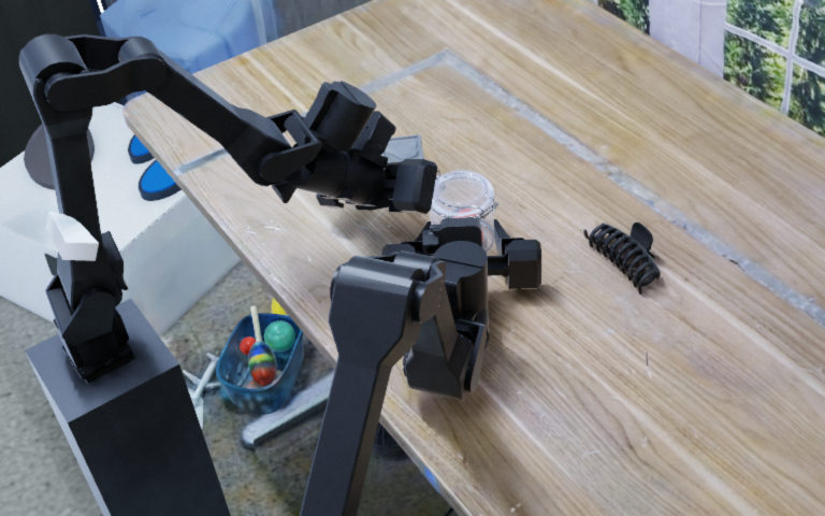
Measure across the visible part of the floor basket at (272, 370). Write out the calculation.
Actual span: about 22.3 cm
Opposite edges: (238, 407), (284, 315)
Span in pixels = sqrt((284 - 238)^2 + (407 - 315)^2) = 103 px
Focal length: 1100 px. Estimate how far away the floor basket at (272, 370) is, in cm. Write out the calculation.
Distance from the camera = focal length * actual span / span in pixels = 1100 * 22.3 / 103 = 238.2 cm
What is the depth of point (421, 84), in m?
1.659
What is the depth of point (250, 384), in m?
2.301
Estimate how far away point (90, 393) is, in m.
1.259
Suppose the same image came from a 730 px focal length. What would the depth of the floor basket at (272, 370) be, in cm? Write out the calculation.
Distance from the camera = focal length * actual span / span in pixels = 730 * 22.3 / 103 = 158.0 cm
